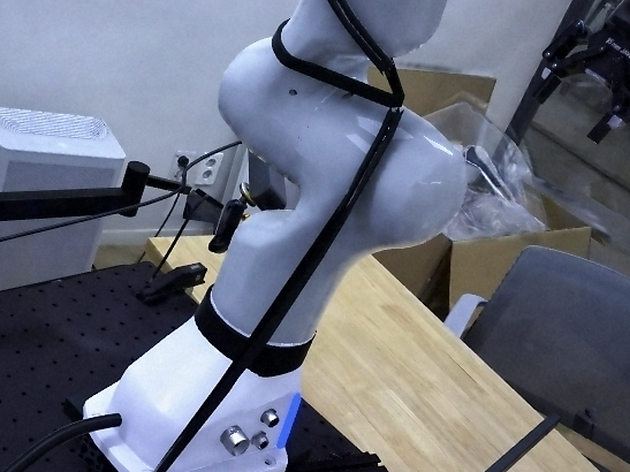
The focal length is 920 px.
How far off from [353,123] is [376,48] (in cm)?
7.8

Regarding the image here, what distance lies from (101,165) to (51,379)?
144.4cm

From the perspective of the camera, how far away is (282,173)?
81.9 cm

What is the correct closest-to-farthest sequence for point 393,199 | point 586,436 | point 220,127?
point 393,199 → point 586,436 → point 220,127

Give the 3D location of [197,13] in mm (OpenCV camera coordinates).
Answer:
(-342, -650, 2649)

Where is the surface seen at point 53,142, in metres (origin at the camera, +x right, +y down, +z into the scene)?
(-0.669, -0.241, 2.298)

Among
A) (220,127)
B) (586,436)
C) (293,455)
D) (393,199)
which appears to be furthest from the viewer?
(220,127)

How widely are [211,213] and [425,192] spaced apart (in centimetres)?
41.7

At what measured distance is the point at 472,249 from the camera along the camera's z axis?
271.9 centimetres

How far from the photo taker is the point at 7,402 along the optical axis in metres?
0.919

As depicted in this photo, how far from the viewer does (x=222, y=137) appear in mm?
2982

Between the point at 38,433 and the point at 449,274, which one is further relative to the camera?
the point at 449,274

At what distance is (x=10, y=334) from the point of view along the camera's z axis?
101.1cm

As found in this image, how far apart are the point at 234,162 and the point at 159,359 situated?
2183 millimetres

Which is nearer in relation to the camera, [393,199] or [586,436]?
[393,199]

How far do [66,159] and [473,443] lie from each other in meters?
1.277

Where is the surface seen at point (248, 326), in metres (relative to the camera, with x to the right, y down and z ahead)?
(-0.063, 0.084, 0.856)

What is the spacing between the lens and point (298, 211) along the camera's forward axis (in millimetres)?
799

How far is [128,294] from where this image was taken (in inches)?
45.86

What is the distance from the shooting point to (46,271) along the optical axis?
2455mm

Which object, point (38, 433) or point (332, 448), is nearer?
point (38, 433)

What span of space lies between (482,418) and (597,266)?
1.896 ft

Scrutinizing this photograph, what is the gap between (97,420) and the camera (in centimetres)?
83.3
